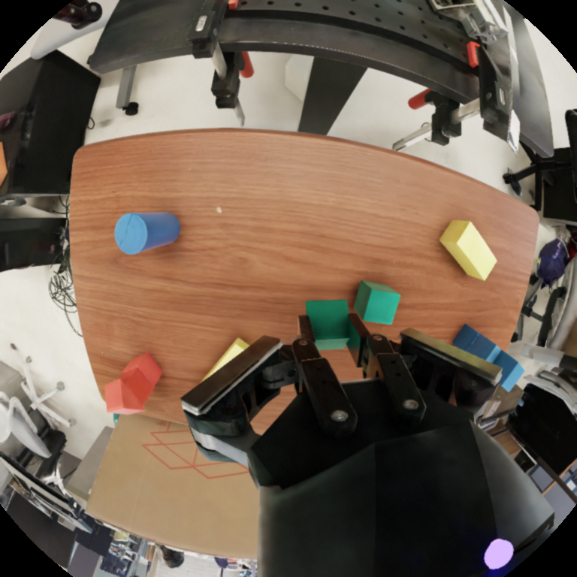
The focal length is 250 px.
Query: Assess if the green block at pixel column 336, row 311 is at a larger distance from the camera than the yellow block at pixel column 481, row 261. (yes/no)
Result: No.
Query: Assess if the green cube at pixel column 374, row 303 is at a larger distance from the camera than the surface at column 351, row 359. (yes/no)
Result: No.
Query: Assess if the blue cylinder block at pixel column 131, row 231 is at a larger distance from the camera than the white chair at pixel column 59, row 388. (yes/no)
Result: No.
Query: Assess if the red cube at pixel column 137, row 388 is at a larger distance from the camera than the surface at column 391, row 368. (yes/no)
Result: Yes.
